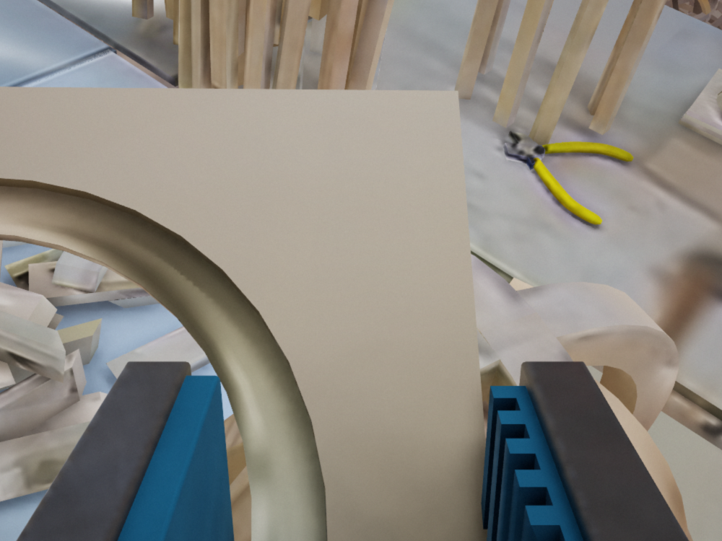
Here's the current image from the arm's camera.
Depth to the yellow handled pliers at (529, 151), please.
~0.703 m

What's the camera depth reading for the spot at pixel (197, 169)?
~0.096 m

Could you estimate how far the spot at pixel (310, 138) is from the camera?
~0.099 m

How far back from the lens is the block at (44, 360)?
~0.407 m

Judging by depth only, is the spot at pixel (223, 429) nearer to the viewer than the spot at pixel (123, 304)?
yes

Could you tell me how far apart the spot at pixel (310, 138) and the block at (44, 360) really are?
~0.356 m

